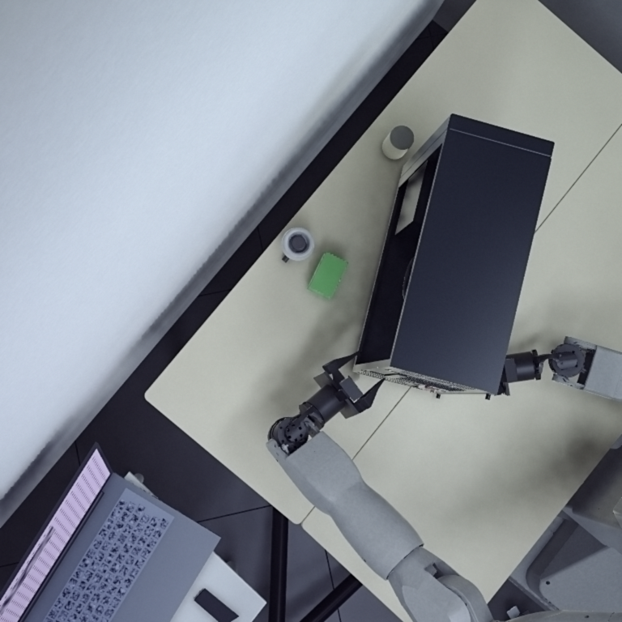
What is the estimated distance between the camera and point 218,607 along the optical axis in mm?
2251

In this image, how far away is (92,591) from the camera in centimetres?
221.9

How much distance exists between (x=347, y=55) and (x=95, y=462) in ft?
3.018

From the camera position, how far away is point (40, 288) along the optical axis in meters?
0.956

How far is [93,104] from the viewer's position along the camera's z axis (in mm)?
674

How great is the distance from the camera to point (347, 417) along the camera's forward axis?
205.6cm

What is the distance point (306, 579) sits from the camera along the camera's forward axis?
9.498 ft

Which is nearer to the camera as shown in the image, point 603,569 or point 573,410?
point 573,410

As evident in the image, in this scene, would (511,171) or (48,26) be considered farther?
(511,171)

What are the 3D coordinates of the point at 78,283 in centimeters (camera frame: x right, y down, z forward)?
(-24.3, -2.8, 111.3)

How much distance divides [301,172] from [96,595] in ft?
4.278

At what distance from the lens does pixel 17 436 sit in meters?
1.637

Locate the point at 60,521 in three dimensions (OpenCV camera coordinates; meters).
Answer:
(-0.489, 0.410, 2.078)

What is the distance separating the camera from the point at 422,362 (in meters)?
1.748

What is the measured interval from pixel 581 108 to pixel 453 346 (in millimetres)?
774

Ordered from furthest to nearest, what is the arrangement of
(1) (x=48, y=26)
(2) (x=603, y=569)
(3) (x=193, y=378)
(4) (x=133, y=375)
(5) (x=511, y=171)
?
(4) (x=133, y=375), (2) (x=603, y=569), (3) (x=193, y=378), (5) (x=511, y=171), (1) (x=48, y=26)

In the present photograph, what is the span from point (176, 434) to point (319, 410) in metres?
0.984
